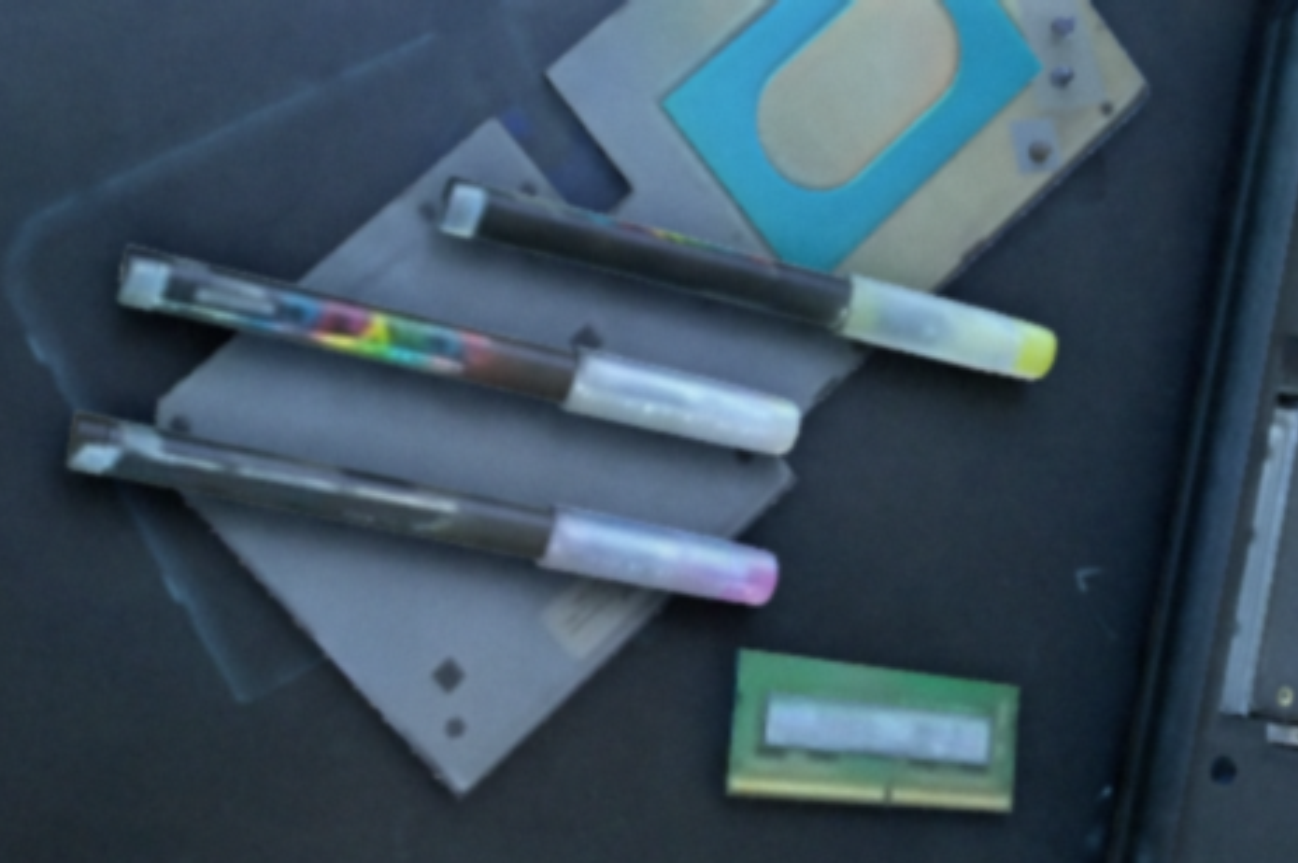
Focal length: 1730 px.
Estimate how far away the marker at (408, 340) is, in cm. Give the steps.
Real span ≈ 14.0 cm
Edges: (121, 275), (798, 429)
Apparent span = √((798 − 121)² + (429 − 275)²) = 694 px
Depth = focal length × real span ÷ apparent span = 1730 × 14.0 ÷ 694 = 34.9 cm
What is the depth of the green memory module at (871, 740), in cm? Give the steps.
Real span ≈ 3.0 cm
Edges: (866, 803), (879, 667)
Apparent span = √((879 − 866)² + (803 − 667)²) = 137 px
Depth = focal length × real span ÷ apparent span = 1730 × 3.0 ÷ 137 = 37.9 cm
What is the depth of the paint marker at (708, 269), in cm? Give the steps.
Real span ≈ 13.9 cm
Edges: (440, 203), (1054, 356)
Apparent span = √((1054 − 440)² + (356 − 203)²) = 633 px
Depth = focal length × real span ÷ apparent span = 1730 × 13.9 ÷ 633 = 38.0 cm
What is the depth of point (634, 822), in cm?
36.9
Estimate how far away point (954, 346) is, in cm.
37.4
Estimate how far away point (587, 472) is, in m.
0.361
